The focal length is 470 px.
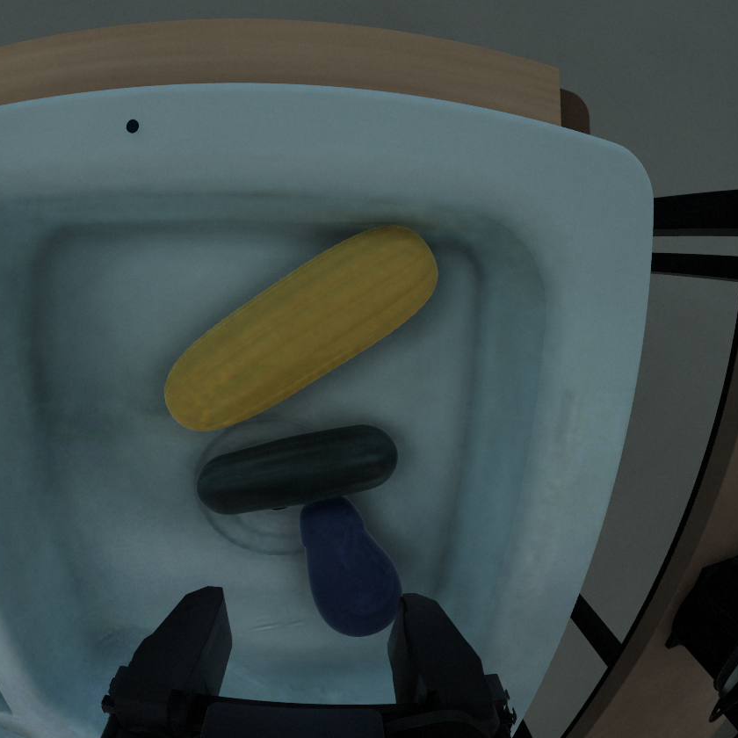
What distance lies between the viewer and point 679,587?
0.294 m

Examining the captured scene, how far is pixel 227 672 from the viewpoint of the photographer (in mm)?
176

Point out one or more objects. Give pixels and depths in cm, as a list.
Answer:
- dark green cucumber (348,458): 14.7 cm

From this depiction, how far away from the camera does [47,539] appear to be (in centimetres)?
14.5

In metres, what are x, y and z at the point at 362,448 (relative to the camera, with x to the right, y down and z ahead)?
(-0.002, 0.025, 0.148)

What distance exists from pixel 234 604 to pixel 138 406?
0.095 meters

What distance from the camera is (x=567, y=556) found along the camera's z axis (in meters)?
0.133

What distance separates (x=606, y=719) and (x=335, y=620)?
1.307 ft

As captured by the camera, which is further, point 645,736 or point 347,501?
point 645,736

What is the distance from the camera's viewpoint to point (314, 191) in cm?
10.3

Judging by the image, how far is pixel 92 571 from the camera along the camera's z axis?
0.538ft

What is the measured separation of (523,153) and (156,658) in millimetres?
153

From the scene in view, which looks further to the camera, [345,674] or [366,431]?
[345,674]

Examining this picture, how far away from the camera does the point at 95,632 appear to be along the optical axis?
0.167 m

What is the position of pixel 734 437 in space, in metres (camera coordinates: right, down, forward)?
(0.274, 0.050, 0.272)

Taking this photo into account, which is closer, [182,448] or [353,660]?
[182,448]

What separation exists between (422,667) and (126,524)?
0.129 metres

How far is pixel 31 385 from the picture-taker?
0.139m
